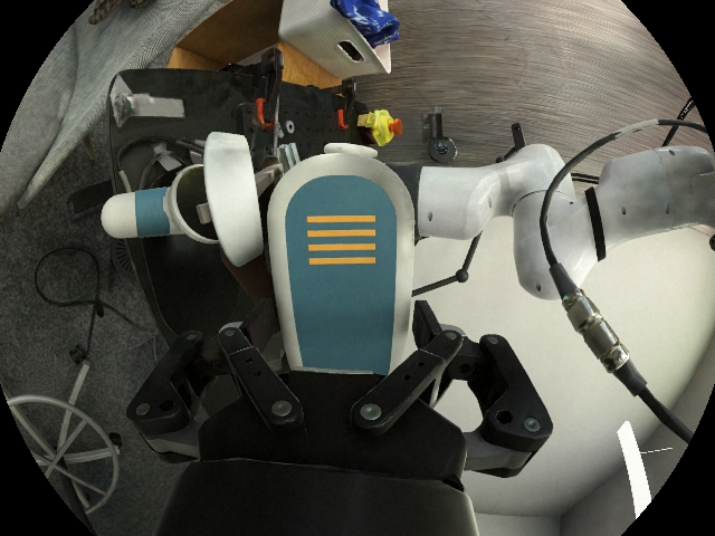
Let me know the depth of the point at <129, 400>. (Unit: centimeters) 67.0 cm
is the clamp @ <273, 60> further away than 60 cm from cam no
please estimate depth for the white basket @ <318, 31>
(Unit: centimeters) 36.5 cm
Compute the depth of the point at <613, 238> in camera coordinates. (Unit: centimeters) 20.4 cm
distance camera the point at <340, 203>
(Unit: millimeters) 125 mm
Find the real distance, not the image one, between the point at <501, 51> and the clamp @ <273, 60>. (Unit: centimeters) 79.9 cm
